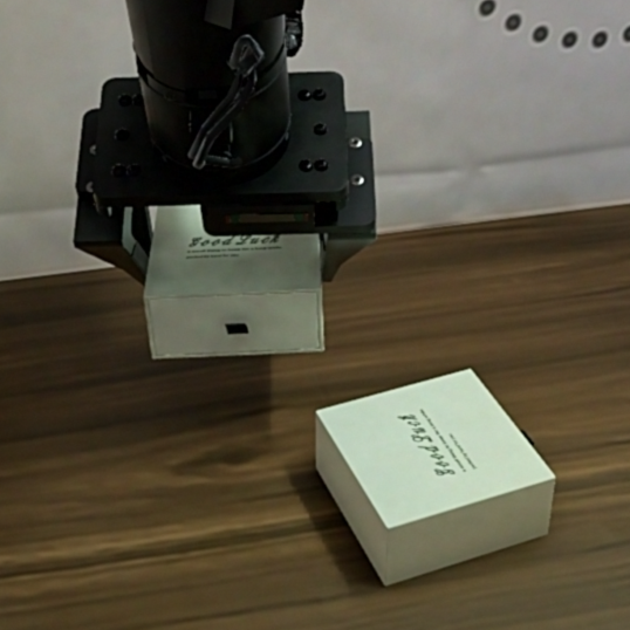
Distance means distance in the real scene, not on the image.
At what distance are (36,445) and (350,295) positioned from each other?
19.2 cm

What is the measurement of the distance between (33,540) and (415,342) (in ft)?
0.730

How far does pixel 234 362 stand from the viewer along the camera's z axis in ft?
2.215

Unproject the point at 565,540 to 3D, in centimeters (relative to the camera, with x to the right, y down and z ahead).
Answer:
(10.8, 9.8, 57.7)

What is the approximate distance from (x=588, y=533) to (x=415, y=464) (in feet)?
0.276

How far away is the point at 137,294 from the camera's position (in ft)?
2.370

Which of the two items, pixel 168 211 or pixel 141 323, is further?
pixel 141 323

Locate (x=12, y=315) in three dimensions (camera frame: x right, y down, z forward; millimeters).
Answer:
(-162, 0, 708)

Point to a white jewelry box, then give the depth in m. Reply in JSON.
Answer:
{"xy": [416, 507], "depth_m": 0.544}

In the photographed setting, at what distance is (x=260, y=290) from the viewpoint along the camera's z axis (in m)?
0.574

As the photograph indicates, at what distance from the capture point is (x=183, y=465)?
615 millimetres

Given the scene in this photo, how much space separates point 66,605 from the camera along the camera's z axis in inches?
21.61

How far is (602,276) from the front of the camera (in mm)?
733

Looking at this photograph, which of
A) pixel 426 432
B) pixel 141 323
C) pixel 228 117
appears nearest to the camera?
pixel 228 117

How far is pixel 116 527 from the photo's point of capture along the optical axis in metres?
0.584

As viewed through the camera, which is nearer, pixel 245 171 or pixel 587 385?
pixel 245 171

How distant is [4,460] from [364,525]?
0.177 meters

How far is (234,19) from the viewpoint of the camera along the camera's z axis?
42.9 centimetres
